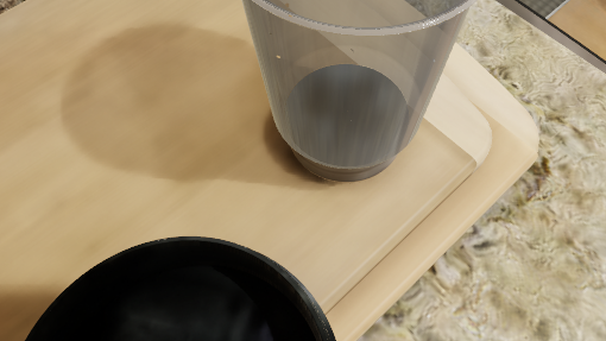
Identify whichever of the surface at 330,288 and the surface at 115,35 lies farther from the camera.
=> the surface at 115,35
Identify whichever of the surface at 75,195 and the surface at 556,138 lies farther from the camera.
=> the surface at 556,138
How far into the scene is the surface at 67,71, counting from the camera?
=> 32.4 cm
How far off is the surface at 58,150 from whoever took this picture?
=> 29.8 cm
